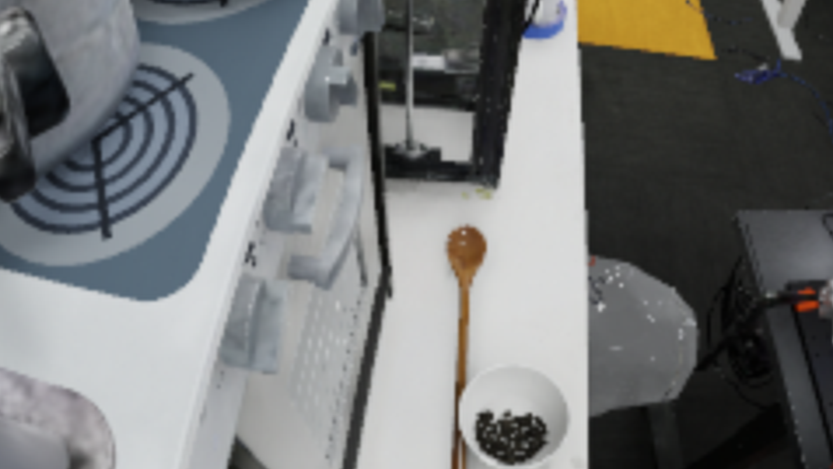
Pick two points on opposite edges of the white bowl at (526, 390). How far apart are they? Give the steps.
True size ~ 11.7 cm
Opposite edges: (459, 416), (570, 416)
Apparent size = 570 - 459 = 111 px
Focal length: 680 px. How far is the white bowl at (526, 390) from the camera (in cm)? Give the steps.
Depth = focal length * true size / apparent size = 680 * 11.7 / 111 = 71.7 cm
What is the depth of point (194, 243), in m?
0.22
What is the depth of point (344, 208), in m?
0.38
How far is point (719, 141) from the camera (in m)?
2.21
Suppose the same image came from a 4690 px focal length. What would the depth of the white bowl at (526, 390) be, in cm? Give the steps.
Depth = focal length * true size / apparent size = 4690 * 11.7 / 111 = 494.4 cm
